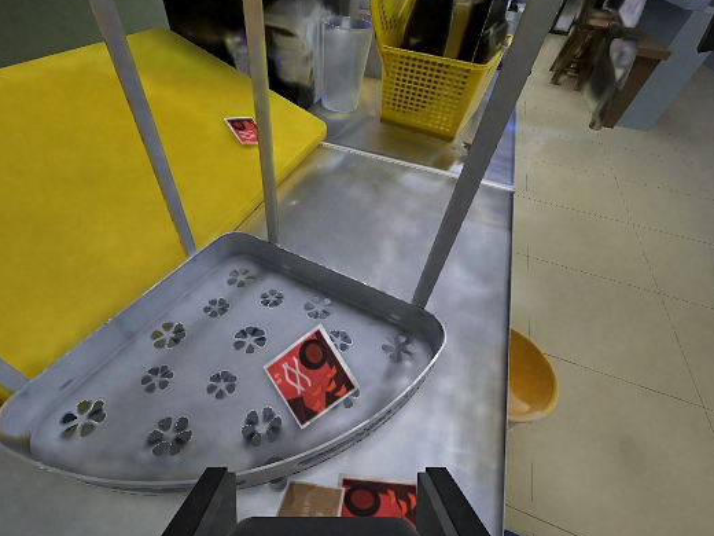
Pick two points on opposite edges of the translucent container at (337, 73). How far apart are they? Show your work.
Real size ≈ 8.8 cm
Edge pixels: (321, 64), (365, 64)
Size in the image = 365 − 321 = 44 px
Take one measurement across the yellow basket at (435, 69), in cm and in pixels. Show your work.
Real size ≈ 21.6 cm
Edge pixels: (379, 55), (502, 55)
Size in the image = 502 − 379 = 123 px
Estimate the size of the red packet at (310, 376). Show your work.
Real size ≈ 5.7 cm
Edge pixels: (280, 395), (341, 357)
Size in the image = √((341 − 280)² + (395 − 357)²) = 72 px
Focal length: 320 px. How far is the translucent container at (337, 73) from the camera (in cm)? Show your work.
Depth = focal length × real size / size in the image = 320 × 8.8 / 44 = 64.0 cm
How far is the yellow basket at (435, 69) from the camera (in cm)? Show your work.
Depth = focal length × real size / size in the image = 320 × 21.6 / 123 = 56.2 cm
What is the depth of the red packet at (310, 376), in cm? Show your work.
Depth = focal length × real size / size in the image = 320 × 5.7 / 72 = 25.3 cm
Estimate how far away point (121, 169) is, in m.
0.377
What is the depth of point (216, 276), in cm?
31.9
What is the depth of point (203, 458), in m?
0.212
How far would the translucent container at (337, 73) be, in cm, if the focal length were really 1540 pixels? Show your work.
Depth = focal length × real size / size in the image = 1540 × 8.8 / 44 = 308.0 cm
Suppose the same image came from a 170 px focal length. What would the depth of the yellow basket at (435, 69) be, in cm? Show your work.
Depth = focal length × real size / size in the image = 170 × 21.6 / 123 = 29.9 cm
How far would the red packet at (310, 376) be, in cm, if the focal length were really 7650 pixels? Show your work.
Depth = focal length × real size / size in the image = 7650 × 5.7 / 72 = 605.6 cm
